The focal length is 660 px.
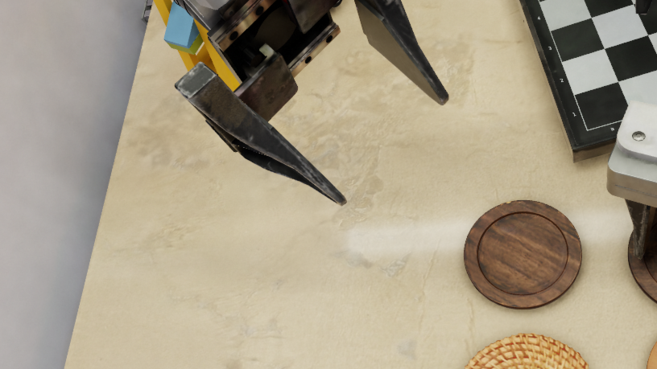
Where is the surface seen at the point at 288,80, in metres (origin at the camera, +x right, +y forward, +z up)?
(-0.026, 0.425, 0.067)

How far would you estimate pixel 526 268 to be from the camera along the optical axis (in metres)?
0.51

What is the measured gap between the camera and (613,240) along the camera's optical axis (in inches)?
19.51

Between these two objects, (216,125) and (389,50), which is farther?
(389,50)

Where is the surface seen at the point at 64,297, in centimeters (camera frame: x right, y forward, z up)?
(-27.2, 68.6, -11.7)

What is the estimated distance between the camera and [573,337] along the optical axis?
476mm

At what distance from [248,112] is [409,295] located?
240 mm

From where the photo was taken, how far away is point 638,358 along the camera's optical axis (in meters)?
0.45

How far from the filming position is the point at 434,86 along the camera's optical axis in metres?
0.41

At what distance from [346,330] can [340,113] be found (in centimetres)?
21.6

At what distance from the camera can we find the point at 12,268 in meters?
0.63

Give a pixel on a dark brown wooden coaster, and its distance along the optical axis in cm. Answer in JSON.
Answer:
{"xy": [527, 262], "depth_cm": 50.7}

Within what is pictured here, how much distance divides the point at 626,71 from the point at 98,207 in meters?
0.56

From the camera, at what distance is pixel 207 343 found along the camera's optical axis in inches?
23.00

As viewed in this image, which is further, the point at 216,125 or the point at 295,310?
the point at 295,310

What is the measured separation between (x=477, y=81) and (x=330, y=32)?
0.22 m

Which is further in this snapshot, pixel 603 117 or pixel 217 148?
pixel 217 148

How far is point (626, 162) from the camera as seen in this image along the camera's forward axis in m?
0.33
